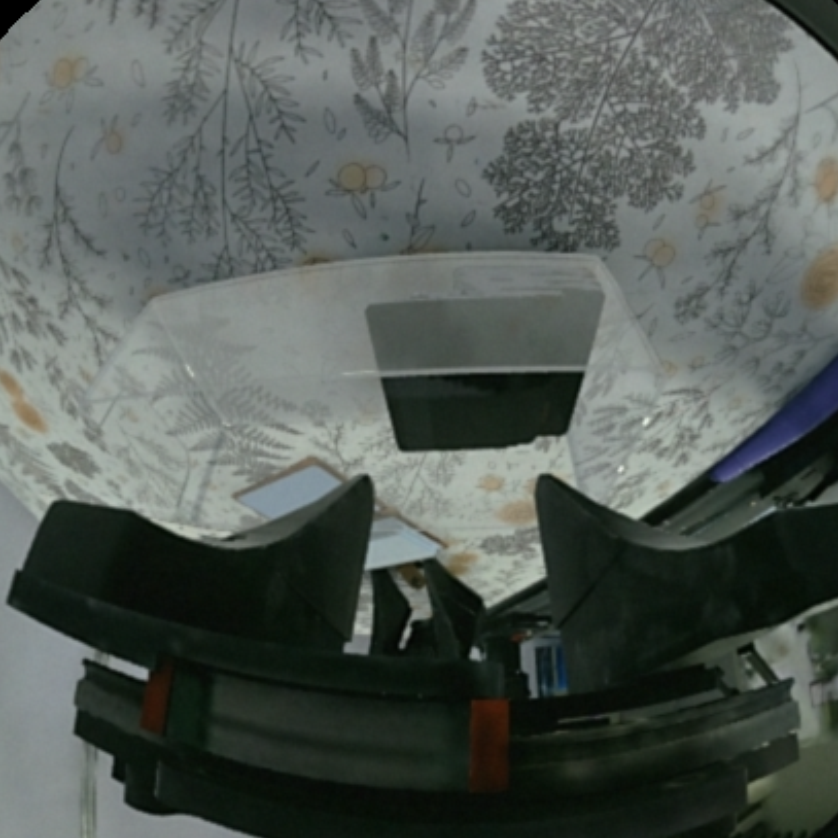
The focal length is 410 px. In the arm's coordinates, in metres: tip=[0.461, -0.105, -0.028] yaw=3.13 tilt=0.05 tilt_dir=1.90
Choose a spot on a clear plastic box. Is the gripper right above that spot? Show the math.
Clear plastic box: at (246, 419)
Going straight down, the gripper lands at: (452, 395)
Gap right in the picture ≈ -0.116 m
Gap up in the picture ≈ -0.039 m
Picture right, in the arm's axes = (cos(yaw), sin(yaw)) = (cos(3.13), sin(3.13)) = (-1.000, 0.012)
Picture up, in the arm's axes = (-sin(yaw), cos(yaw)) = (-0.012, -1.000)
Move = gap right · picture right + gap up · picture up = -0.116 · (-1.000, 0.012) + (-0.039) · (-0.012, -1.000) = (0.116, 0.038) m
New position = tip + move = (0.461, -0.105) + (0.116, 0.038) = (0.577, -0.067) m
Distance to move = √(0.116² + 0.038²) = 0.122 m
Lined up (within 0.02 m)? 0.122 ≥ 0.02, so no
